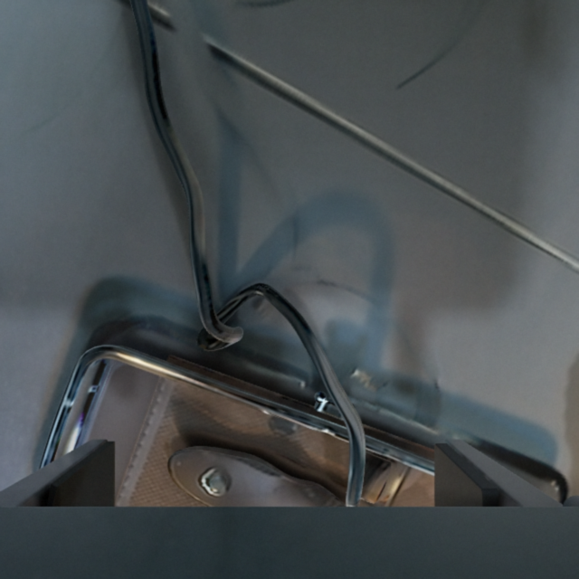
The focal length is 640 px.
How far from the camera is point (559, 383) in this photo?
0.215 meters

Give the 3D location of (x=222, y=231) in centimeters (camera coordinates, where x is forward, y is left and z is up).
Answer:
(20.2, 2.1, 1.8)

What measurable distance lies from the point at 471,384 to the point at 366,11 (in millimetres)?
124

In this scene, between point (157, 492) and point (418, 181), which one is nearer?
point (418, 181)

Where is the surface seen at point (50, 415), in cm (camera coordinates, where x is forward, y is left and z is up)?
(22.0, 8.3, -4.4)

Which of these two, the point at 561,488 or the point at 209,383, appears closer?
the point at 209,383

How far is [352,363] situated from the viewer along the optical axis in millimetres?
214

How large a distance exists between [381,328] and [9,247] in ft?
0.403

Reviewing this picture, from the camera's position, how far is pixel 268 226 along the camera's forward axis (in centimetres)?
20.1

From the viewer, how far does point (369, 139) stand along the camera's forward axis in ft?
0.636

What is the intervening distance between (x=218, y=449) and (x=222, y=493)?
1.4cm

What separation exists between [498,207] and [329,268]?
0.184 ft

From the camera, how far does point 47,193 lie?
199mm

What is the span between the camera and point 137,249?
204 millimetres

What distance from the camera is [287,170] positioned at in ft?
0.645

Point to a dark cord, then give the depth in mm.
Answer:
(216,334), 184 mm

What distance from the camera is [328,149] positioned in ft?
0.639

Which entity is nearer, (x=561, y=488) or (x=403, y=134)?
(x=403, y=134)
